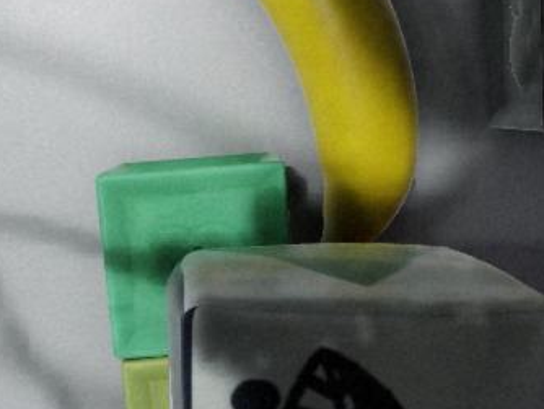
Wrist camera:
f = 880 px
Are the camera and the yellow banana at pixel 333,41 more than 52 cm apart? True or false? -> false
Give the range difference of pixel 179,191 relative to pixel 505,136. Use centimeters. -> -5.6
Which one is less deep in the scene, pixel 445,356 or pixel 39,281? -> pixel 445,356
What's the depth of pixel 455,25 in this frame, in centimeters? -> 30.1
